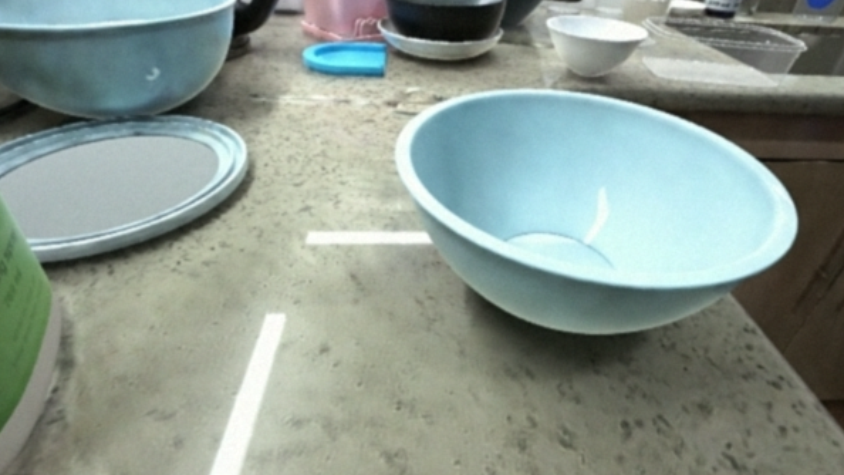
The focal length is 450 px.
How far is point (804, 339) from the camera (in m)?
0.94
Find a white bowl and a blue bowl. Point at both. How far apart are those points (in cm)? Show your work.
White bowl: pixel (601, 41), depth ≈ 53.4 cm
Blue bowl: pixel (127, 66), depth ≈ 34.1 cm
Difference across the image ≈ 42.7 cm
Depth difference = 53.4 - 34.1 = 19.3 cm
Distance = sqrt(difference across the image^2 + depth difference^2) = sqrt(42.7^2 + 19.3^2) = 46.9 cm
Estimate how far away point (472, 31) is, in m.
0.59
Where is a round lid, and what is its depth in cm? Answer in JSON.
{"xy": [168, 161], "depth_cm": 34.3}
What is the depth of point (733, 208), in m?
0.23
